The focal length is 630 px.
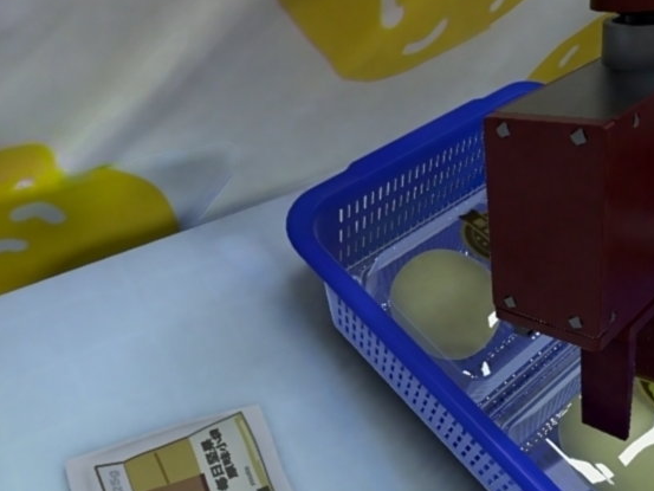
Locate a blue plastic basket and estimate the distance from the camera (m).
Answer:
(309,214), 0.378 m

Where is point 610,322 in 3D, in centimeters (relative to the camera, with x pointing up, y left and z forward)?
(-2.7, -10.1, 22.4)

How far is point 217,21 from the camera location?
35.9cm

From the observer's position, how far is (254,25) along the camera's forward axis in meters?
0.378

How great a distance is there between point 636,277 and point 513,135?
0.237ft

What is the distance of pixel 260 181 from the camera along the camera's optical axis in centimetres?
51.0

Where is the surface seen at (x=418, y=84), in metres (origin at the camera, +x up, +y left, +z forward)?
(0.130, -0.074, 0.520)

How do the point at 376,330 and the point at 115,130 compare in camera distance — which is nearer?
the point at 376,330

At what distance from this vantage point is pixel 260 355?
43.6cm

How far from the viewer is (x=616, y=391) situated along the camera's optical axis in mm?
287

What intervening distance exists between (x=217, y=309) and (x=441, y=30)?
26.7cm

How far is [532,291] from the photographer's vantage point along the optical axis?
0.233 m

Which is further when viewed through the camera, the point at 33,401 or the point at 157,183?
the point at 157,183

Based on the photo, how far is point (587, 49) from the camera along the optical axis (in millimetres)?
662

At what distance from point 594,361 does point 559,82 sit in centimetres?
12.9

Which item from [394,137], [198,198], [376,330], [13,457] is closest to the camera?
[376,330]

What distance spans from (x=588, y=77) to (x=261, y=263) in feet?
0.976

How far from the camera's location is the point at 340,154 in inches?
21.22
